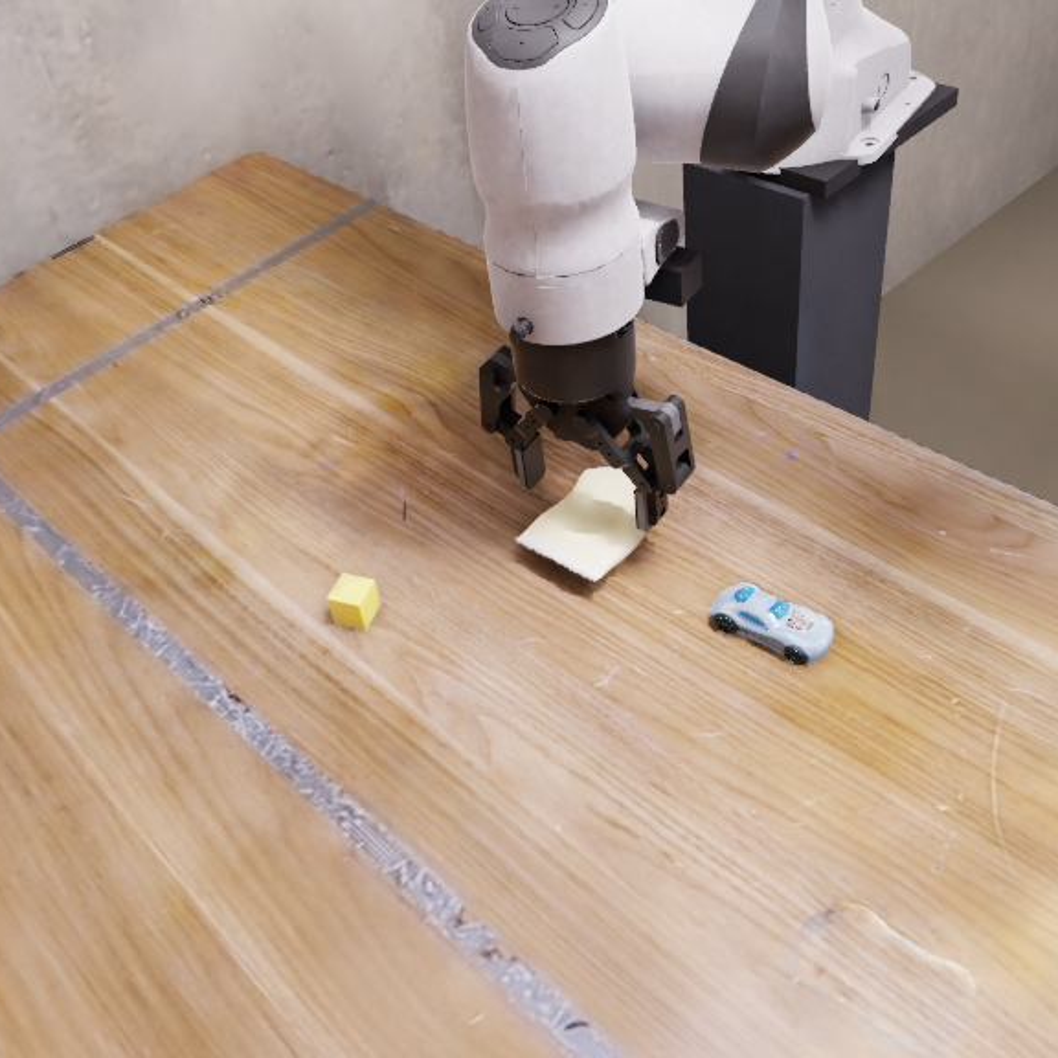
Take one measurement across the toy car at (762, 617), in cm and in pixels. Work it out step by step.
True span: about 7.4 cm
Edge pixels: (717, 597), (829, 648)
Apparent span = sqrt((829 - 717)^2 + (648 - 597)^2) = 123 px
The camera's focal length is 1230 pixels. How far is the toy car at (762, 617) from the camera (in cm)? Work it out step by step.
Distance from the camera = focal length * true span / apparent span = 1230 * 7.4 / 123 = 74.0 cm
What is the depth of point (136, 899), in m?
0.71
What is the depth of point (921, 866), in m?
0.63
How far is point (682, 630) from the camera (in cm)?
77.4
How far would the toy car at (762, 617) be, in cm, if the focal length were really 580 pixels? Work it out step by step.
Distance from the camera = focal length * true span / apparent span = 580 * 7.4 / 123 = 34.9 cm
